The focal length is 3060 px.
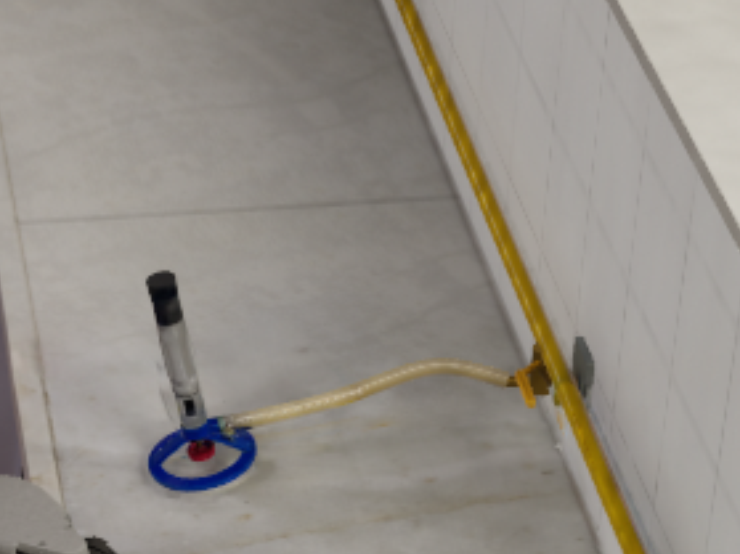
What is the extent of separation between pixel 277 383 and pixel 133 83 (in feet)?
2.24

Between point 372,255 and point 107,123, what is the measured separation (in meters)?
0.43

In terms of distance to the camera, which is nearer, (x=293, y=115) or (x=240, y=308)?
(x=240, y=308)

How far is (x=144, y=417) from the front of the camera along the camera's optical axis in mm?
3270

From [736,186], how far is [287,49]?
1399mm

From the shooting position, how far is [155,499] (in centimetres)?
314.9

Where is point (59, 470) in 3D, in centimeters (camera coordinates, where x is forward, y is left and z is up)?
(317.6, 32.3, -20.1)

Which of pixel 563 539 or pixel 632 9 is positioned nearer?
pixel 632 9

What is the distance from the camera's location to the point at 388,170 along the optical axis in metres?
3.73

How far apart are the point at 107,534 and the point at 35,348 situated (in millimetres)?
338

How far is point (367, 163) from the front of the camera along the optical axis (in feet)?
12.27

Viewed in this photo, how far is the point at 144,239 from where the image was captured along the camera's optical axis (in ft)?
11.71

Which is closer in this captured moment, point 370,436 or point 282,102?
point 370,436

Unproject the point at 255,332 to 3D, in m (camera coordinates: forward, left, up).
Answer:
(3.418, 0.127, -0.062)

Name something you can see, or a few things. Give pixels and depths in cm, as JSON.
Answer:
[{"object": "laboratory gas burner", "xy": [189, 412], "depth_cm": 314.7}]

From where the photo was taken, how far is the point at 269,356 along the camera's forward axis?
3379mm

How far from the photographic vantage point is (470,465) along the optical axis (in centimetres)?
322.7

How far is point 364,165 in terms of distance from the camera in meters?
3.74
